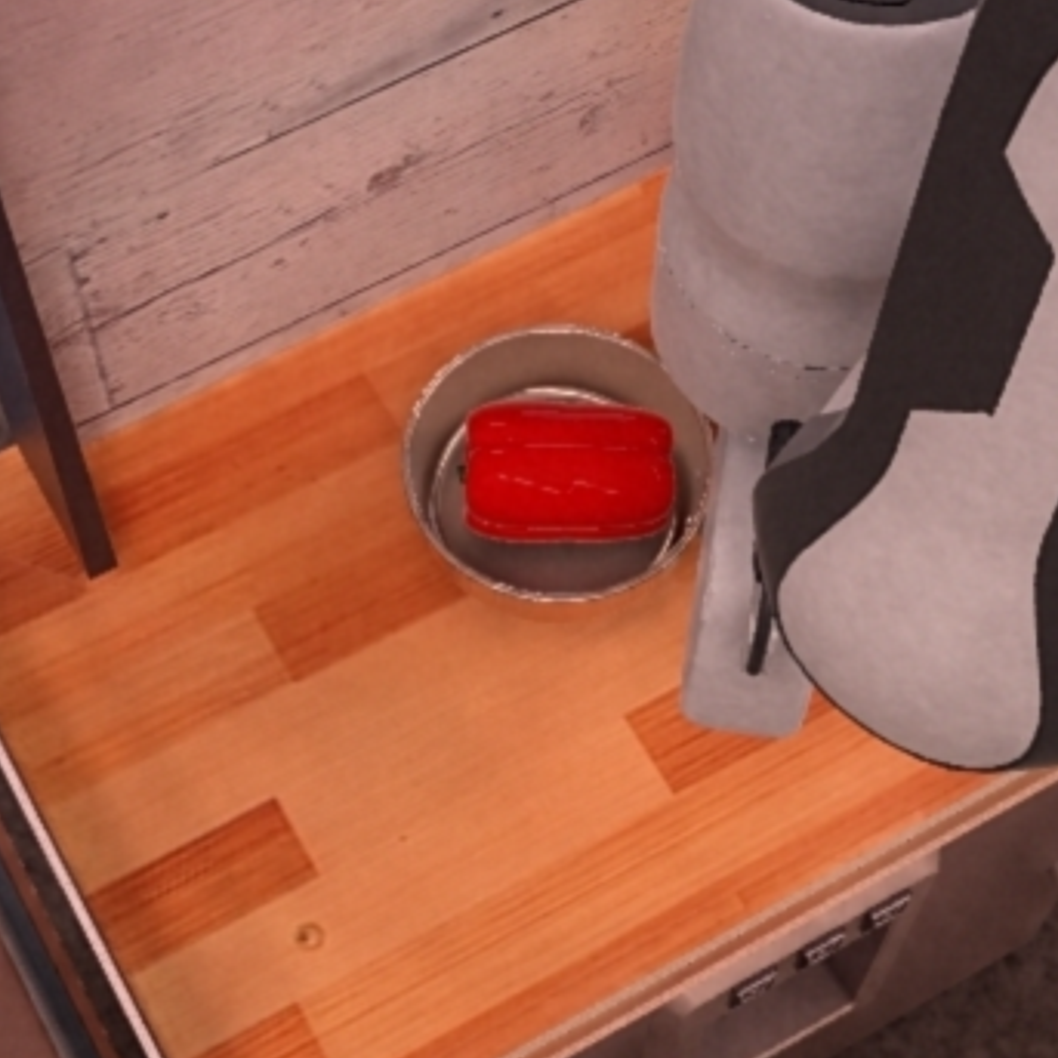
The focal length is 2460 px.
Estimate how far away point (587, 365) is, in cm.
82.8
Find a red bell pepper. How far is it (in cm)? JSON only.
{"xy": [603, 470], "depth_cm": 77.9}
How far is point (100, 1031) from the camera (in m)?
1.20
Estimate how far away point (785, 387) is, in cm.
64.1
